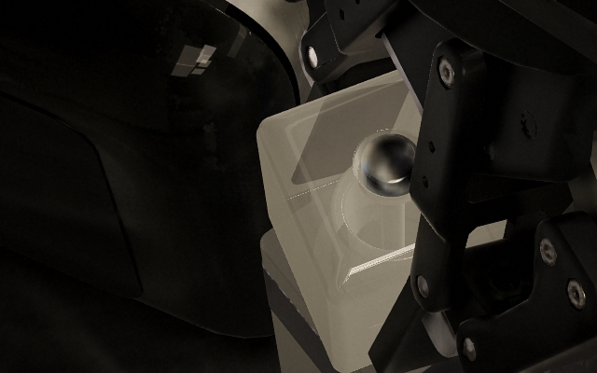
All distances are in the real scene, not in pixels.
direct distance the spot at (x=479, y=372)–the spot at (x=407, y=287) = 3.4 cm
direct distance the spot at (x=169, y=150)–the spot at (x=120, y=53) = 3.0 cm
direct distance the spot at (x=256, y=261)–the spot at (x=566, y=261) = 23.8 cm
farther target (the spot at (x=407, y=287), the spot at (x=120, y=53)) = the spot at (x=120, y=53)
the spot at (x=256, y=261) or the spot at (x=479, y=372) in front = the spot at (x=479, y=372)
